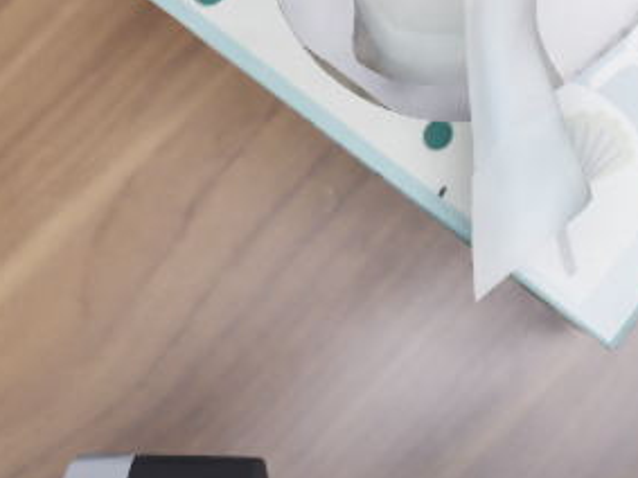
Operator: For the point at 273,188 and the point at 546,210, which is farther from the camera? Use a full sentence.
Robot: Measured from the camera, the farther of the point at 273,188 and the point at 546,210 is the point at 273,188.
Operator: Taking depth into account, what's the distance between the point at 273,188 and the point at 66,404? Use a full sentence.
Robot: The estimated distance from the point at 66,404 to the point at 273,188 is 0.071 meters.
Operator: How much is the distance from the point at 104,470 to the point at 5,145? Use a full sentence.
Robot: The point at 104,470 and the point at 5,145 are 0.251 meters apart.
